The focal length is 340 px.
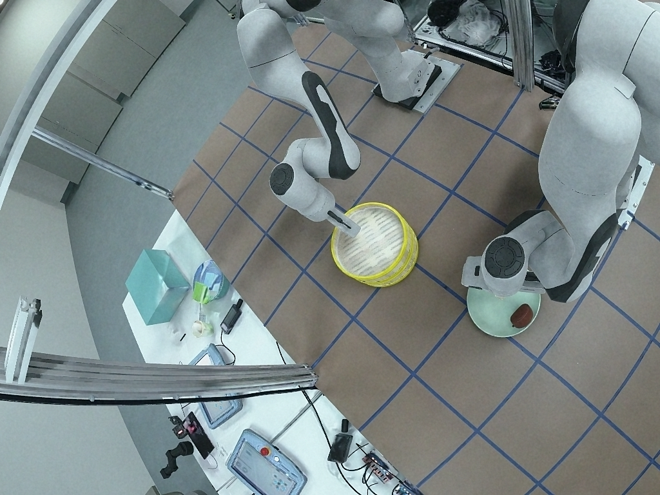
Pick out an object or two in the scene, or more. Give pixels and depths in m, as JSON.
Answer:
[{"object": "teach pendant", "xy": [276, 468], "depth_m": 1.036}, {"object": "teal box", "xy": [158, 287], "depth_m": 1.405}, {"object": "black adapter", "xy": [233, 311], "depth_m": 1.313}]

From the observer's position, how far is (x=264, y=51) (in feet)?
1.921

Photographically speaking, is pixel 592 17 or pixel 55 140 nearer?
pixel 592 17

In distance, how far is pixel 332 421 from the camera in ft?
3.377

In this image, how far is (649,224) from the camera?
648 mm

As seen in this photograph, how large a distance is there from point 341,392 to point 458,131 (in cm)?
89.1

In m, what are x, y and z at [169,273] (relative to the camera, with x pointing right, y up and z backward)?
(-0.758, -0.124, -1.498)

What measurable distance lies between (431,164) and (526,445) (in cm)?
86.0

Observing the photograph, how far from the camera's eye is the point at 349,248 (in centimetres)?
98.0

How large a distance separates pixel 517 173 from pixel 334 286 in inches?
25.86

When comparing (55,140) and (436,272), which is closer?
(436,272)

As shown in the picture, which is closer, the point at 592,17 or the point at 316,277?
the point at 592,17

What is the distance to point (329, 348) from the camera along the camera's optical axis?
3.345 ft

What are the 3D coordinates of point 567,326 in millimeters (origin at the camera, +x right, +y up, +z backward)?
(607, -202, -714)

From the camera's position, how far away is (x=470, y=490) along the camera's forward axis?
70.3 centimetres

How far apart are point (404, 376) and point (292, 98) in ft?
2.484

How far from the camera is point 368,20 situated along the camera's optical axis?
754mm

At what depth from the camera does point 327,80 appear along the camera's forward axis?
52.80 inches
